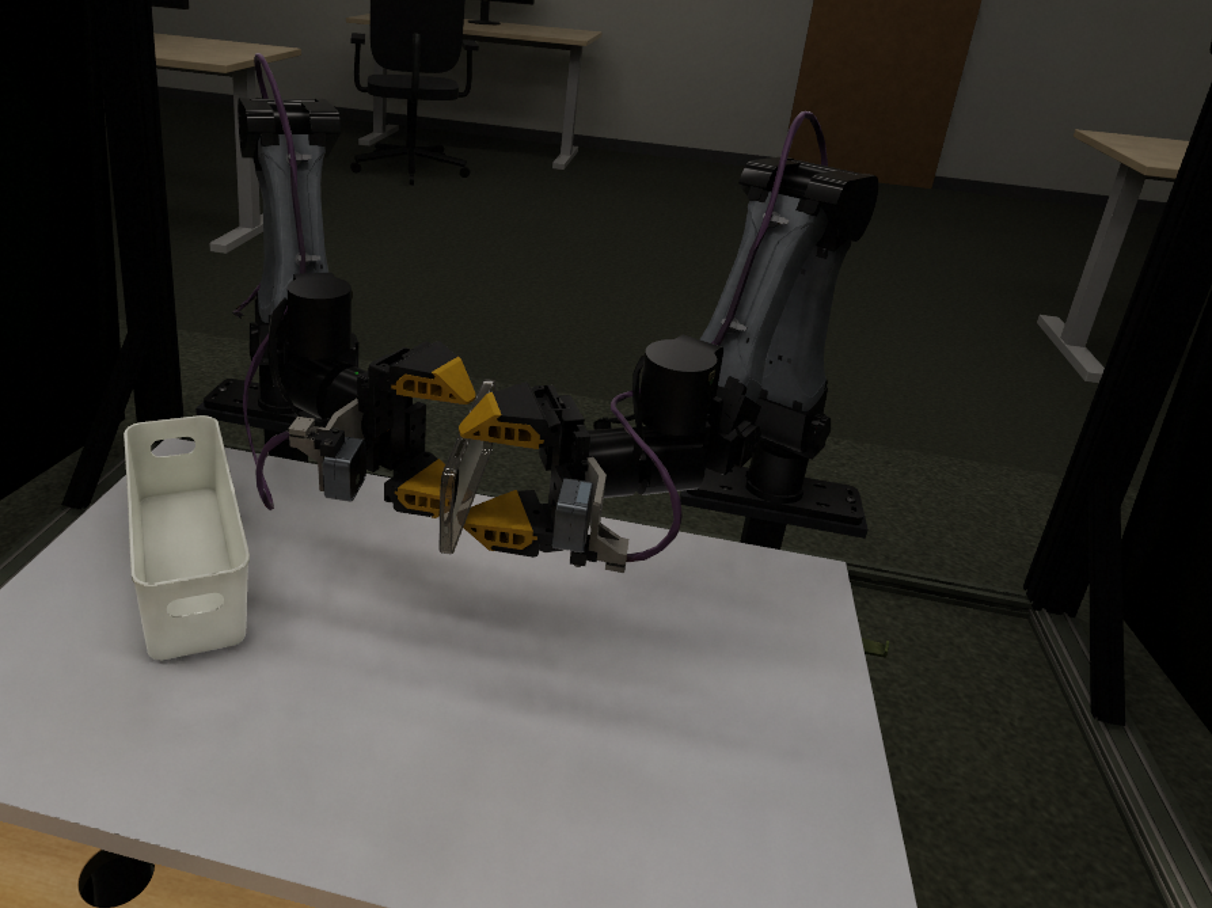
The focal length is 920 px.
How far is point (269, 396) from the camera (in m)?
1.165
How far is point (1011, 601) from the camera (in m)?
1.922
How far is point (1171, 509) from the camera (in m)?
1.754
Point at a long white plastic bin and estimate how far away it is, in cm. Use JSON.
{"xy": [205, 600], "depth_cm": 87.5}
